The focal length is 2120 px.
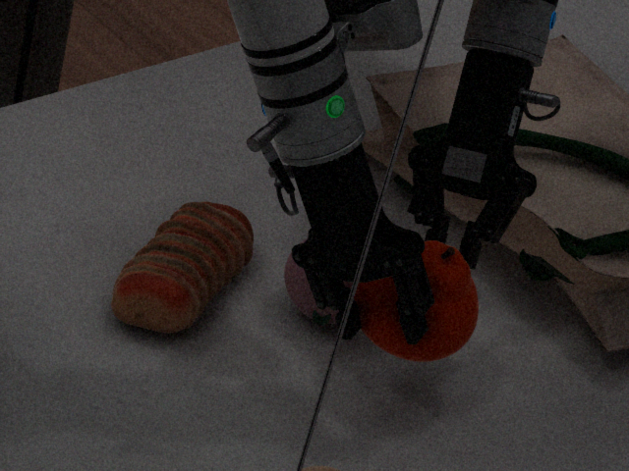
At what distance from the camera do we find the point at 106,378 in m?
1.42

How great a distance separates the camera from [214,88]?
1735 millimetres

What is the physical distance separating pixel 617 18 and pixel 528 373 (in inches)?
22.13

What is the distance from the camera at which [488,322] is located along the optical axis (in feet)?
5.14

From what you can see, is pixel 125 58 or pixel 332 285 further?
pixel 125 58

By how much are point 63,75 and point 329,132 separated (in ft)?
5.84

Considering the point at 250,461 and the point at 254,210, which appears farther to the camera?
the point at 254,210

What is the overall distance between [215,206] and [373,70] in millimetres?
316

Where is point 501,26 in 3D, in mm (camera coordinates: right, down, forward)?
(127, -143, 1441)

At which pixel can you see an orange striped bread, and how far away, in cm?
(195, 237), 150.0 cm

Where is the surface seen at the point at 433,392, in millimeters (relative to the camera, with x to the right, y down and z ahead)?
(84, 110, 1489)

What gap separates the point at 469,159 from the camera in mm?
1456

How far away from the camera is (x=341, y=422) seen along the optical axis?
4.728ft

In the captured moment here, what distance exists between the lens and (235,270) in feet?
5.02

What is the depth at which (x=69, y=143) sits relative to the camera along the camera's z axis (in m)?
1.63

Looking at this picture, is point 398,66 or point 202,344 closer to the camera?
point 202,344

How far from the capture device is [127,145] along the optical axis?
164.4cm

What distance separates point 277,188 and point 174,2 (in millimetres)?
1936
